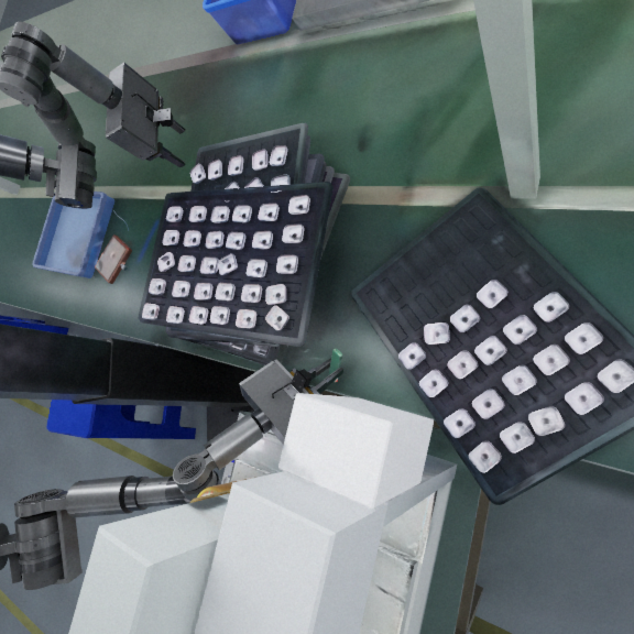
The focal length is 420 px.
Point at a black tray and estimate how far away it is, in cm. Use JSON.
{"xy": [433, 285], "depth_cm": 76.3}
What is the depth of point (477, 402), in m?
0.69
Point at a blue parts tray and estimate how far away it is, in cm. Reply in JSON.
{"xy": [70, 233], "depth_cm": 137.3}
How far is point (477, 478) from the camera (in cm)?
66.4
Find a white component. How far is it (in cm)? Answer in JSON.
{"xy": [618, 371], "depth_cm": 60.6}
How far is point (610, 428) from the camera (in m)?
0.60
